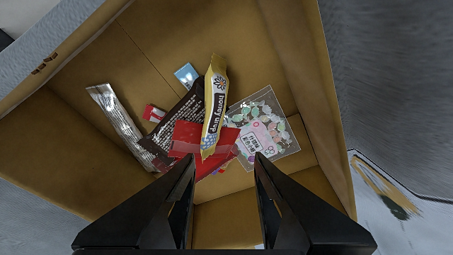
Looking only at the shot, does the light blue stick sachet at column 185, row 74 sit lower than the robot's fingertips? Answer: no
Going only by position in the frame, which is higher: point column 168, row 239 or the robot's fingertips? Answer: the robot's fingertips
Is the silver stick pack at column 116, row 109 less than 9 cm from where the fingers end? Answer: no
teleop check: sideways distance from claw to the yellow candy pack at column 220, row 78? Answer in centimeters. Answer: left 0.5 cm
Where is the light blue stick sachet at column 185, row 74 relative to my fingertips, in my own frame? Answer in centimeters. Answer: left 4.7 cm, then up 3.9 cm, then forward 10.3 cm
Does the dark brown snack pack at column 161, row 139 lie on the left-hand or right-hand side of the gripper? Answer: left
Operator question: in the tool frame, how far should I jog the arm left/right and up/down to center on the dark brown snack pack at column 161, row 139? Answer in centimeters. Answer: left 7.6 cm, then down 3.0 cm
